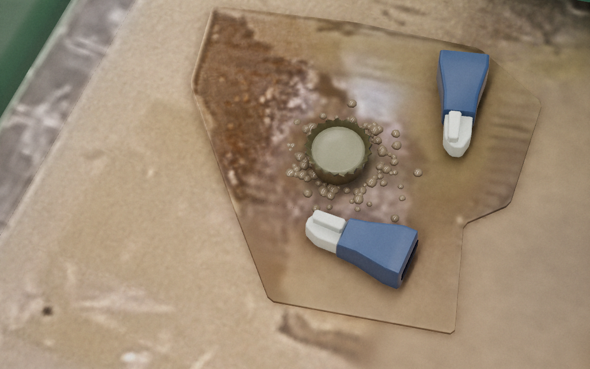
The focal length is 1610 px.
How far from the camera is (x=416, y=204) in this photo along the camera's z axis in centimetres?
74.5

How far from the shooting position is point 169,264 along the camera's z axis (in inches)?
28.82

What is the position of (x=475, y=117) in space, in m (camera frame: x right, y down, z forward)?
(0.084, -0.031, 0.755)

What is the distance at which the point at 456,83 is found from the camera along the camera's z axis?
756mm

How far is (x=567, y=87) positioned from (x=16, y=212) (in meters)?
0.269

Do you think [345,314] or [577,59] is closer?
[345,314]

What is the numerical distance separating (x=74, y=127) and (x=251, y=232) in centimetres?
10.3

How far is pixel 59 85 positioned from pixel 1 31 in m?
0.053

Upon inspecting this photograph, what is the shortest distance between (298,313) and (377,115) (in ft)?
0.359

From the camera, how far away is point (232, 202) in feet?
2.440

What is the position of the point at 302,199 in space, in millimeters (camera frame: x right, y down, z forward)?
(4, 7, 746)

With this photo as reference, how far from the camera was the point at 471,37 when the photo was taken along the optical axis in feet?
2.598

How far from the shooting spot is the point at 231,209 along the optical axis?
0.746 m

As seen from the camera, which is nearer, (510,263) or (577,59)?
(510,263)

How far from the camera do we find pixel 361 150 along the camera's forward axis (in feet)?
2.444

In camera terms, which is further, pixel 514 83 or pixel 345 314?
pixel 514 83

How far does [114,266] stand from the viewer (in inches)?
28.80
